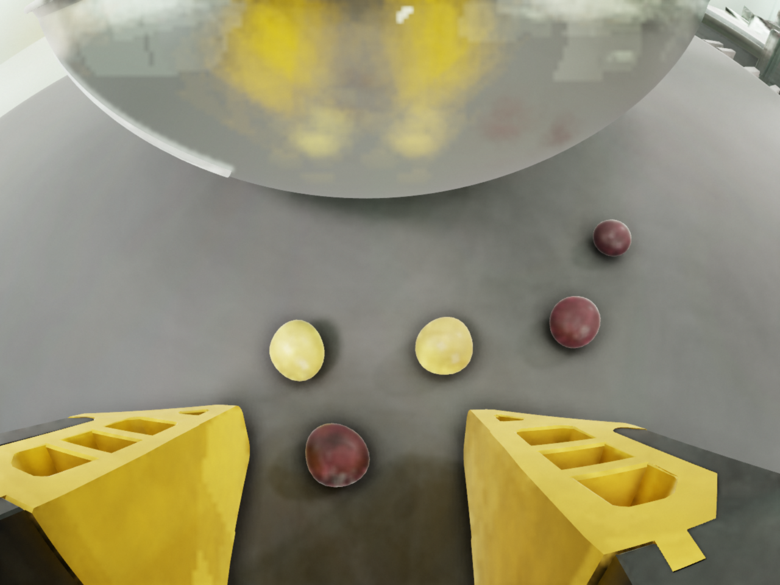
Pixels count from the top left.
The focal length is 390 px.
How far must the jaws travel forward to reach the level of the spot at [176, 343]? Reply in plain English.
Around 23 mm forward.
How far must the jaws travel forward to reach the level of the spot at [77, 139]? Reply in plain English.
Around 125 mm forward.
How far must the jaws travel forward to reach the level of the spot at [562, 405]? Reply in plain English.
Around 10 mm forward.
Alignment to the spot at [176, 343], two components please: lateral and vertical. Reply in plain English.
You'd go 55 mm to the left and 9 mm up.
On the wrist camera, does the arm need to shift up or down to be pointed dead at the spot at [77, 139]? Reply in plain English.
Needs to go up.
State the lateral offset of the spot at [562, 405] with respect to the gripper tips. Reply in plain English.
54 mm to the right to line up with the spot at [562, 405].
